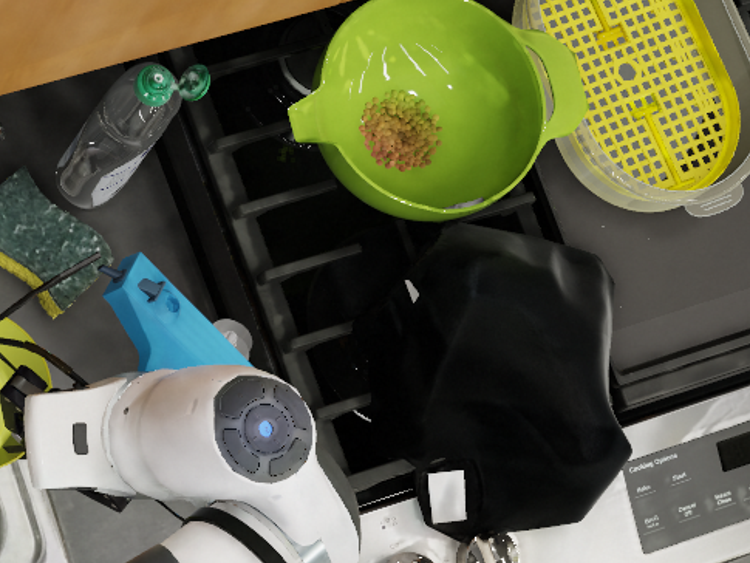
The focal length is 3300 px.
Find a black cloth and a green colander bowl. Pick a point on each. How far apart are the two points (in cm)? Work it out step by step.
Black cloth: at (477, 325), depth ≈ 252.5 cm
Green colander bowl: at (478, 99), depth ≈ 266.8 cm
Difference across the image ≈ 19.1 cm
Depth difference = 266.8 − 252.5 = 14.3 cm
Straight-line distance = √(difference across the image² + depth difference²) = √(19.1² + 14.3²) = 23.9 cm
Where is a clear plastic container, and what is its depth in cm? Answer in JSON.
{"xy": [704, 201], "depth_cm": 267.0}
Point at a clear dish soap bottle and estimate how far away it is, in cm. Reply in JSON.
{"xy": [147, 118], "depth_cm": 251.1}
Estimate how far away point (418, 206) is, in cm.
255.5
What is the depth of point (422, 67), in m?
2.669
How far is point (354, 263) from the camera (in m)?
2.637
